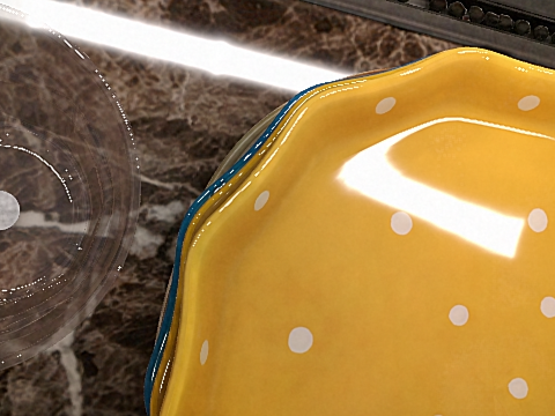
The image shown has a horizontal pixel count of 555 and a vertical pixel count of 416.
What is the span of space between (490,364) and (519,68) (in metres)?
0.087

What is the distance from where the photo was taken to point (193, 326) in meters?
0.189

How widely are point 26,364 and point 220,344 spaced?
8.4 centimetres

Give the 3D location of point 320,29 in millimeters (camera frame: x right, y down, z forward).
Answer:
(16, -66, 283)

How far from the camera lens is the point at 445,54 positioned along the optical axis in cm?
22.0

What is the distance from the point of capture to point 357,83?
211mm

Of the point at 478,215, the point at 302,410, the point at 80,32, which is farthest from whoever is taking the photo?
the point at 80,32

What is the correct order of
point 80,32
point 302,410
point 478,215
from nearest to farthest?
point 302,410 → point 478,215 → point 80,32

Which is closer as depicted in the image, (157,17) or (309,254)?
(309,254)

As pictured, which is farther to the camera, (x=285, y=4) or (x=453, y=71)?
(x=285, y=4)

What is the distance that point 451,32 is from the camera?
0.968 ft

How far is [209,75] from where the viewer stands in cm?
27.3

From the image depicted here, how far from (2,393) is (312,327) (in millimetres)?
110

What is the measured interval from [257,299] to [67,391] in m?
0.086

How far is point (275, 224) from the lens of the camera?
0.705 feet

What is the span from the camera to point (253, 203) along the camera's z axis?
0.660ft

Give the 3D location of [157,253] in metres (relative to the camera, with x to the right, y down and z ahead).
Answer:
(-0.041, 0.016, 0.265)

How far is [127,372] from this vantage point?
0.853 ft

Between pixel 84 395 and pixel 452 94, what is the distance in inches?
6.06

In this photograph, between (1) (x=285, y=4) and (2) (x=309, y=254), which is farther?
(1) (x=285, y=4)

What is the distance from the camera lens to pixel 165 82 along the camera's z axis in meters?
0.269

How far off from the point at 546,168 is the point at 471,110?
31 mm

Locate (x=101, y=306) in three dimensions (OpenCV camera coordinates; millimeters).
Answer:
(-60, 33, 259)
